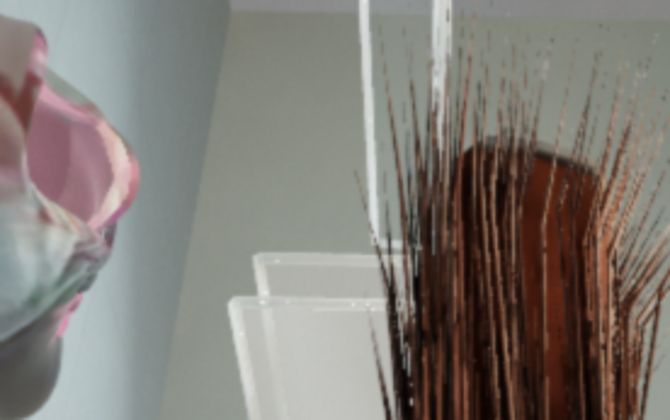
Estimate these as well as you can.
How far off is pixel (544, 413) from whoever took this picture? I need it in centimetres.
17.2cm
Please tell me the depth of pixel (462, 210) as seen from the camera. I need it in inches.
7.4in
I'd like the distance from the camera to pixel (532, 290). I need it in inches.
7.2in
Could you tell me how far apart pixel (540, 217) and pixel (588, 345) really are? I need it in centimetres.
2.1cm
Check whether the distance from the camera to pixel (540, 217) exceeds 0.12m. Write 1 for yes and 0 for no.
1
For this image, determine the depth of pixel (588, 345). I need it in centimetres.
17.7cm
